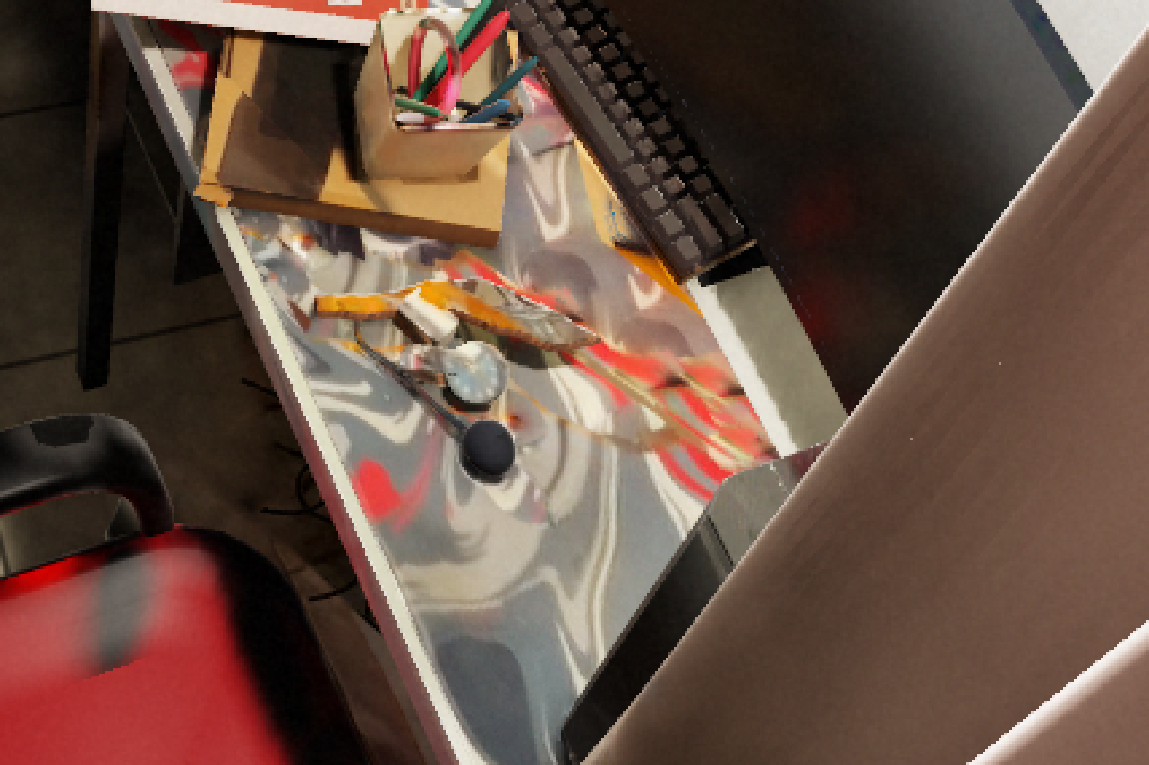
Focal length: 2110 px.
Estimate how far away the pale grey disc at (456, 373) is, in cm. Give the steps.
Physical size ~ 7.5 cm
Opposite edges: (400, 373), (507, 373)
Size in the image = 507 - 400 = 107 px
Distance = focal length * physical size / size in the image = 2110 * 7.5 / 107 = 147.9 cm
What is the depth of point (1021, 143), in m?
1.155
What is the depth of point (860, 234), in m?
1.335
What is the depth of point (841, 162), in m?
1.334
